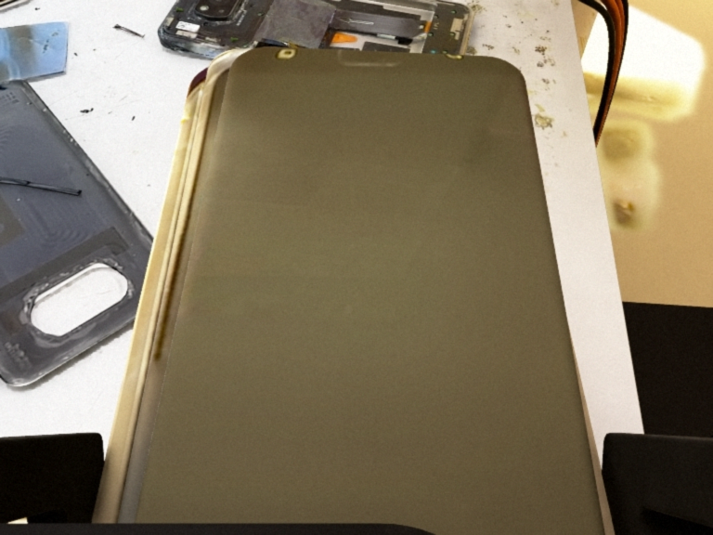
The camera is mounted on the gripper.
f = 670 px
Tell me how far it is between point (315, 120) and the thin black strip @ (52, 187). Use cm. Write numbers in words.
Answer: Twenty centimetres.
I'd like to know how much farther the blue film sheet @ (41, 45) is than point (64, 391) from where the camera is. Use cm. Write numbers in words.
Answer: Eleven centimetres.
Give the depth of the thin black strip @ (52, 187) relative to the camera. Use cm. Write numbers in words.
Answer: Thirty centimetres.
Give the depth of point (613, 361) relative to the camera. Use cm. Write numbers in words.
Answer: Twenty-six centimetres.
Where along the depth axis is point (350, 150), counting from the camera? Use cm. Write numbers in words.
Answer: Fourteen centimetres.
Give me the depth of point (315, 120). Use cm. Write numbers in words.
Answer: Fifteen centimetres.
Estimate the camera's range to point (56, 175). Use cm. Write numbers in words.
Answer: Thirty-one centimetres.
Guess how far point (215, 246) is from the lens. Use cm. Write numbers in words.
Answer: Thirteen centimetres.
